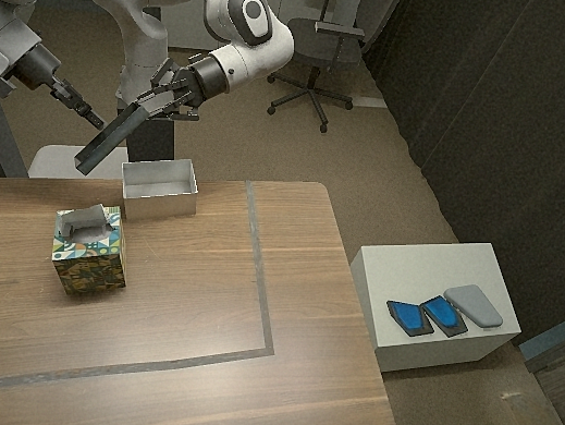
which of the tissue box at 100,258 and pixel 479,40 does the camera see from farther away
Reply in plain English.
Pixel 479,40 is more distant.
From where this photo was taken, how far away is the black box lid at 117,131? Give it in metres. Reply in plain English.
0.72 m or so.
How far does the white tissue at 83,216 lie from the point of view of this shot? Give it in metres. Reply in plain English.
That's 0.73 m.
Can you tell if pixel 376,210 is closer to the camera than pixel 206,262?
Nope.
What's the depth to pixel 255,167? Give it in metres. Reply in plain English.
2.37 m or so.
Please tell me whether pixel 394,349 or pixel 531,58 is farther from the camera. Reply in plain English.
Pixel 531,58 is deeper.
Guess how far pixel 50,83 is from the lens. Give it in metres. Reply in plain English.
About 0.72 m from the camera.
